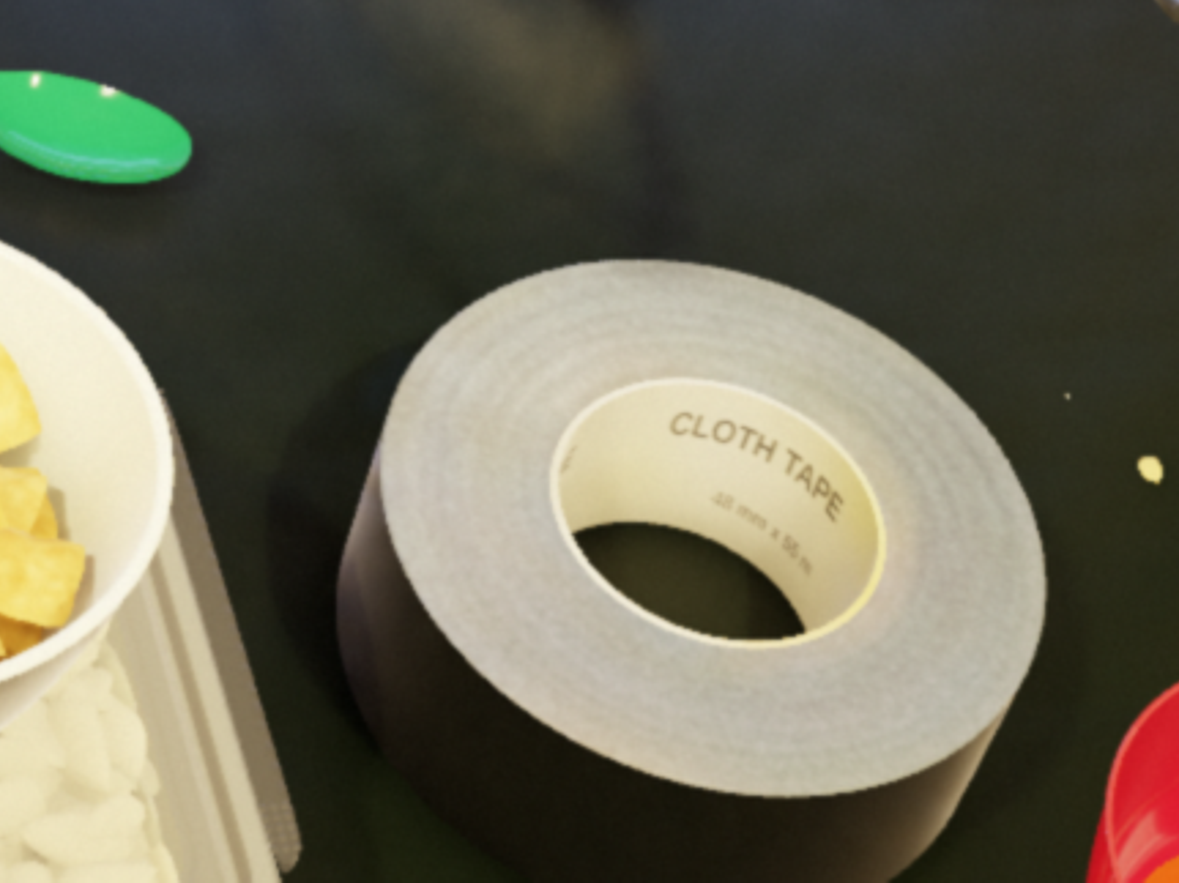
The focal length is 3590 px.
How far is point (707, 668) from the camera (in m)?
0.766
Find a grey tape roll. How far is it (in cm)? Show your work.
Location: (912, 665)
Opposite edges: (339, 571), (1044, 571)
Span in pixels = 1044 - 339 = 705 px
Real span ~ 15.9 cm
Distance from the camera = focal length * real span / span in pixels = 3590 * 15.9 / 705 = 81.0 cm
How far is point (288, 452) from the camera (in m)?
0.845
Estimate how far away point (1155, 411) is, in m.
0.938
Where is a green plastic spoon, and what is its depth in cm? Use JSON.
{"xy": [42, 105], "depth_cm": 89.9}
